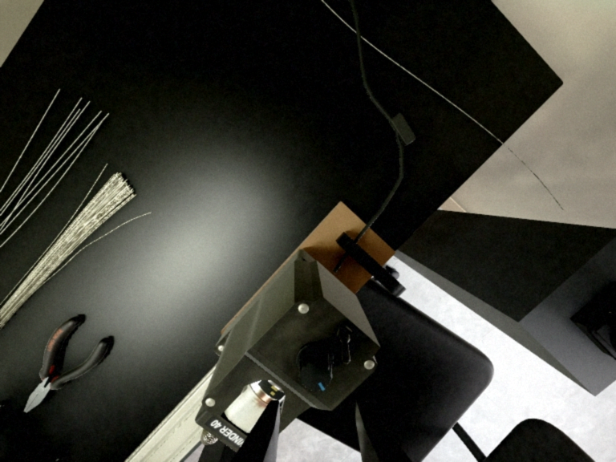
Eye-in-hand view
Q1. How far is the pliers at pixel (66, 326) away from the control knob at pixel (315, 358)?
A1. From the pliers at pixel (66, 326) to the control knob at pixel (315, 358) it is 28.1cm.

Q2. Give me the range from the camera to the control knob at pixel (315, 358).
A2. Along the camera's viewing axis, the control knob at pixel (315, 358) is 12.0cm out.

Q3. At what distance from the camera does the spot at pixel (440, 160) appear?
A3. Relative to the camera, the spot at pixel (440, 160) sits at a depth of 22.0cm.

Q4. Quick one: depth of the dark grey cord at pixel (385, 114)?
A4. From where the picture was taken, the dark grey cord at pixel (385, 114) is about 20.8cm away.

